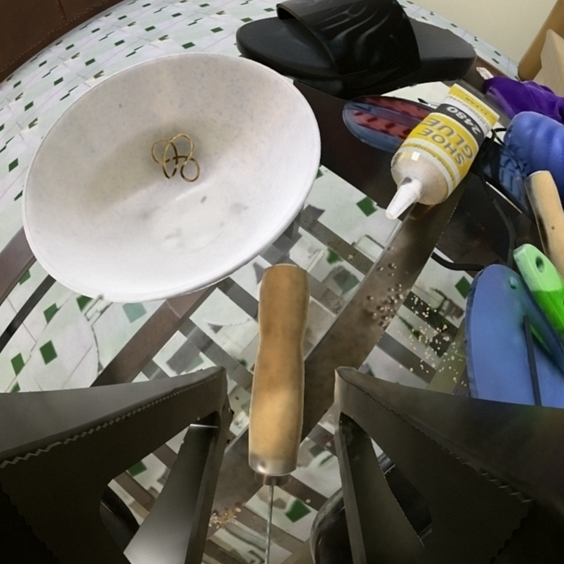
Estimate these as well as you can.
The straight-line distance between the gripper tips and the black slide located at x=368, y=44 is 20 cm.
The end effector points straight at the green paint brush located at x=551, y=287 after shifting 15 cm right and 1 cm up.
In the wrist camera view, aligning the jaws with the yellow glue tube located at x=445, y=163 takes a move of 8 cm right and 7 cm up.
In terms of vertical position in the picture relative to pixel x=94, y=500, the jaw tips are further up.
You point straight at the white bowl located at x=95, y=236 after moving 9 cm left and 4 cm up.
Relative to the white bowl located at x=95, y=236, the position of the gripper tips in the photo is lower.
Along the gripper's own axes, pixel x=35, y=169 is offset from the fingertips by 10 cm left, 7 cm up and 2 cm forward.
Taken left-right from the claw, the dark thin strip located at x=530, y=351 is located 13 cm right.
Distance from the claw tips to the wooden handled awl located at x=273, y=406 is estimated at 3 cm.
